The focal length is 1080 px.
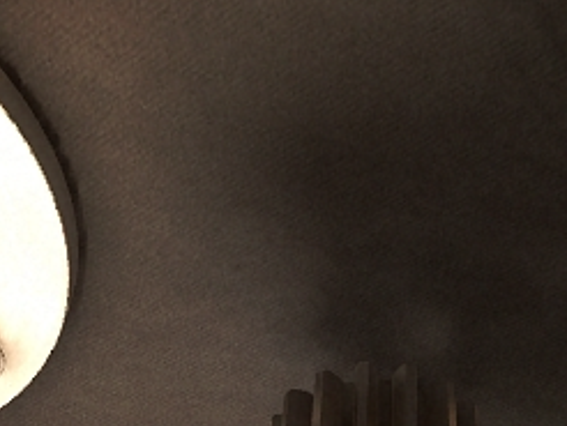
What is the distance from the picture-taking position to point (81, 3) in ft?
0.618

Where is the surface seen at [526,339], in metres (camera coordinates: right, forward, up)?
(0.052, 0.229, -0.027)

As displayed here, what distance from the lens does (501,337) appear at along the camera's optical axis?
0.751ft

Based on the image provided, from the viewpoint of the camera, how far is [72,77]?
0.649 feet

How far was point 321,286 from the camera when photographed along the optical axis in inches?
8.82

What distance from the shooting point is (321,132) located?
200mm

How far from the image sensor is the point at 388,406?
19.8cm

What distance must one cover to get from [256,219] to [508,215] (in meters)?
0.049

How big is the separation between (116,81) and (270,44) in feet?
0.095

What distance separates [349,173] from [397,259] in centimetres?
2.3

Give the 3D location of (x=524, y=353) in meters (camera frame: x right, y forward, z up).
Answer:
(0.053, 0.231, -0.031)

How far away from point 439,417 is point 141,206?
7.1 centimetres

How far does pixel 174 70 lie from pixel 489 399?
0.105m

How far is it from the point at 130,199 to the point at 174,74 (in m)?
0.030

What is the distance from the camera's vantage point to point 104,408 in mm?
254

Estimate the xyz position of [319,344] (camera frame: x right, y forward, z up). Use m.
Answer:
(0.008, 0.235, -0.029)

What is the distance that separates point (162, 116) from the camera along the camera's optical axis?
201 mm

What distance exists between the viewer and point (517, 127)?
19.5 centimetres
